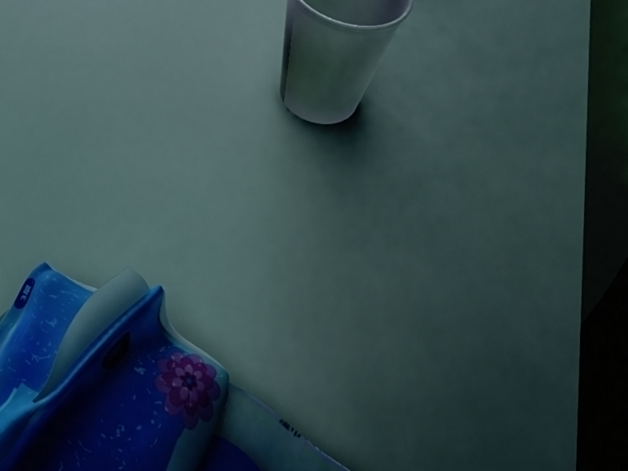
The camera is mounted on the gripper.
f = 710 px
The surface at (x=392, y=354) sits 37.1 centimeters from the camera.
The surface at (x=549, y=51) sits 54.7 centimeters from the camera.
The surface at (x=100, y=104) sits 42.6 centimeters from the camera.
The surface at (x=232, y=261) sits 38.3 centimeters from the camera.
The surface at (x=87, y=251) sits 36.8 centimeters from the camera.
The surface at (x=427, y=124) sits 47.4 centimeters from the camera.
